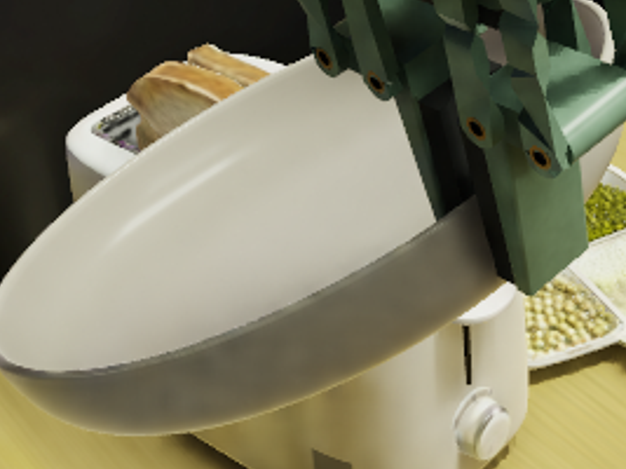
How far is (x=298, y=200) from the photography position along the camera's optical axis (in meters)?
0.499

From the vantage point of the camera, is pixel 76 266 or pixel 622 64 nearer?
pixel 622 64

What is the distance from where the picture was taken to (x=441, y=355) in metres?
0.669

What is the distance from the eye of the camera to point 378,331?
35.6 cm

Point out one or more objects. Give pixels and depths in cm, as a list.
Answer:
- plate (212,245): 50.1 cm

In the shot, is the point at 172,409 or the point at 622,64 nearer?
the point at 622,64

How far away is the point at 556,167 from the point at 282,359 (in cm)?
9.0

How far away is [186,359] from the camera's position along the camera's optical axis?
0.358 m

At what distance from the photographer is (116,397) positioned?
14.74 inches

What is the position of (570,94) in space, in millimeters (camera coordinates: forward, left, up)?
(310, -55, 30)

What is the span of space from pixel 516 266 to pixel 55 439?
499mm

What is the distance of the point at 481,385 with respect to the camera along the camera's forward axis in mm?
706

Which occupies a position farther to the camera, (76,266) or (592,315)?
(592,315)

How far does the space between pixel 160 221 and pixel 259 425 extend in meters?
0.215

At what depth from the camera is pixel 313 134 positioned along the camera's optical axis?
0.540 meters

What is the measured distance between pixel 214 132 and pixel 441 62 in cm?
20.9

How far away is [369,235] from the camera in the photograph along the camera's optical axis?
442mm

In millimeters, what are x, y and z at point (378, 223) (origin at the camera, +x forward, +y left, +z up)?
(447, -20, 3)
